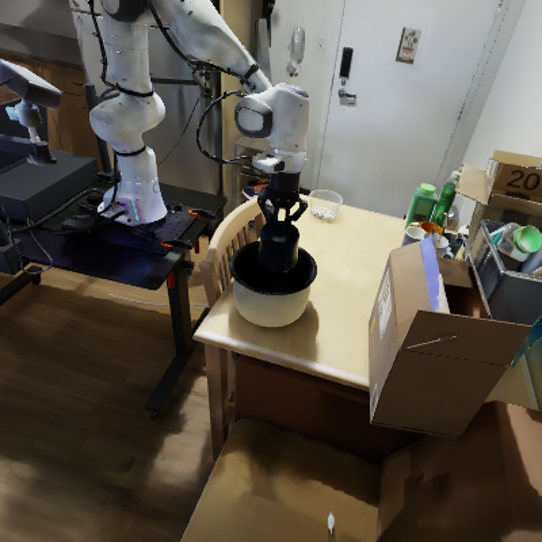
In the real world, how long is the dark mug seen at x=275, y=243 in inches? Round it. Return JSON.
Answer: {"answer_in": 5}
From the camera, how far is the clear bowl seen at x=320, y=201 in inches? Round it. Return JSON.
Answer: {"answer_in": 63}
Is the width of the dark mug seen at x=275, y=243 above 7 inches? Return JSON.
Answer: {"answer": false}
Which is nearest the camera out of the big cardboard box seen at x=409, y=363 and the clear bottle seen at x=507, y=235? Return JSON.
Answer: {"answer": "big cardboard box"}
